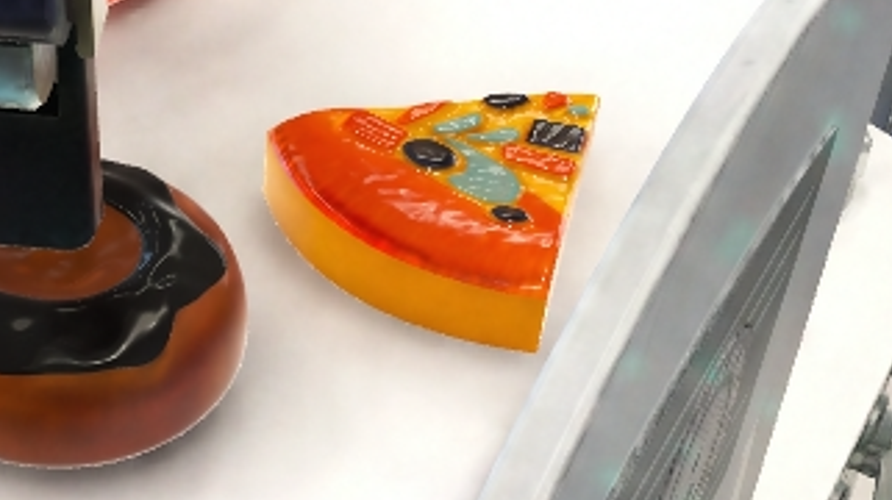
Can I get the width of the orange pizza slice toy near <479, 187>, in centimeters?
=> 5.8
Straight-line distance, the brown donut toy near <168, 343> to the orange pizza slice toy near <479, 187>, in centimeters?
=> 7.3
Tell me how far into the scene the brown donut toy near <168, 343> sits, measured from the camera. (Unit: centimeters)
=> 26.7
Estimate depth: the orange pizza slice toy near <479, 187>. (Unit: centimeters)
=> 31.0
